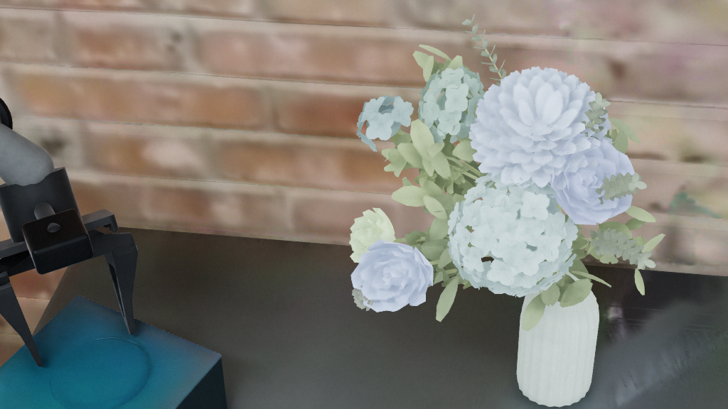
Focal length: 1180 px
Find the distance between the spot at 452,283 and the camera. The estimated depth of the spot at 452,283 from the camera is 83.4 centimeters.
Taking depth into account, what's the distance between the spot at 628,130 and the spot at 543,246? As the crow flies, the spot at 628,130 to the spot at 543,246 is 14.1 centimeters.
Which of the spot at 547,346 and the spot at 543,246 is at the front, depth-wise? Looking at the spot at 547,346 and the spot at 543,246, what sits nearer the lens is the spot at 543,246.
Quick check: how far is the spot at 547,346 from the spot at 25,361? The distance separating the spot at 547,346 and the spot at 25,361 is roughly 42.0 centimeters.
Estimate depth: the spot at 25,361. Along the camera's viewing axis, the spot at 25,361 is 95.4 centimeters out.
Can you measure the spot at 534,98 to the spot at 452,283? The spot at 452,283 lies at a distance from the spot at 534,98 of about 14.3 centimeters.
